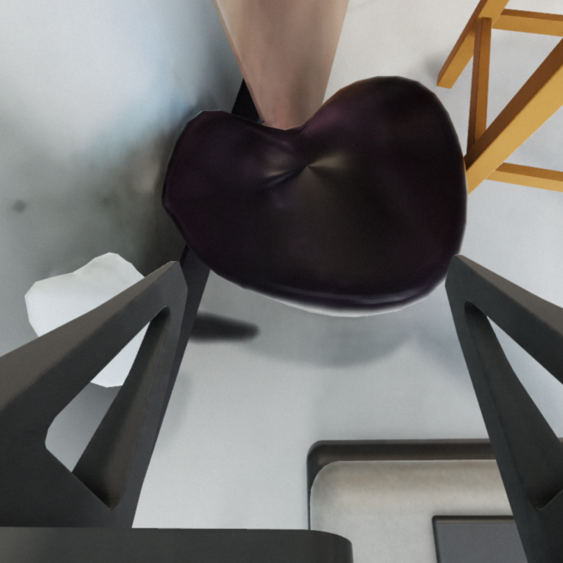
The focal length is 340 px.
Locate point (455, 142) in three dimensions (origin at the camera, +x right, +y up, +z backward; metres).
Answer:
(0.245, 0.198, -0.434)

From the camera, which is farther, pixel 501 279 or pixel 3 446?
pixel 501 279

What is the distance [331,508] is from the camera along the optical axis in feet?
1.480

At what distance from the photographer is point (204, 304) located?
700mm

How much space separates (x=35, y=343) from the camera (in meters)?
0.074

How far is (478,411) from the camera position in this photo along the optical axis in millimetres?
616

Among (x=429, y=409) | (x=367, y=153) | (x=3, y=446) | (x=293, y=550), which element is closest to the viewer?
(x=293, y=550)

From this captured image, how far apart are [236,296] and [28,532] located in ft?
2.144

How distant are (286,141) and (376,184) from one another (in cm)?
13.3

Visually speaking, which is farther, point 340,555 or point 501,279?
point 501,279

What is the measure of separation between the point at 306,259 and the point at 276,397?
0.329 metres

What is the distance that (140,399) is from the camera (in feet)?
0.339

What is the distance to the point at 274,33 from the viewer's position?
404 millimetres

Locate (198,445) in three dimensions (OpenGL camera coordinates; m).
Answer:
(-0.136, -0.265, -0.661)

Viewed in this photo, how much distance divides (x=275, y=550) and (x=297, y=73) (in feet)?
2.056

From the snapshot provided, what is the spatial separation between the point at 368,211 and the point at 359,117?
135 mm

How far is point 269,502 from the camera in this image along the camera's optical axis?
63.5cm

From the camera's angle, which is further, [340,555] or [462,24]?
[462,24]

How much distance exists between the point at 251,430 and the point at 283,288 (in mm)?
337

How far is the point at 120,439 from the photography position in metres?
0.100

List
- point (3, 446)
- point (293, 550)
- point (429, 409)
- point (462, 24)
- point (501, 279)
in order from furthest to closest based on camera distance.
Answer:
1. point (462, 24)
2. point (429, 409)
3. point (501, 279)
4. point (3, 446)
5. point (293, 550)

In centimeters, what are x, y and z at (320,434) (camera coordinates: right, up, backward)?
(7.2, -24.7, -64.1)

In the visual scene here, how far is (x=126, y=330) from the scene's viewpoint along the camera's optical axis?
8.9 cm
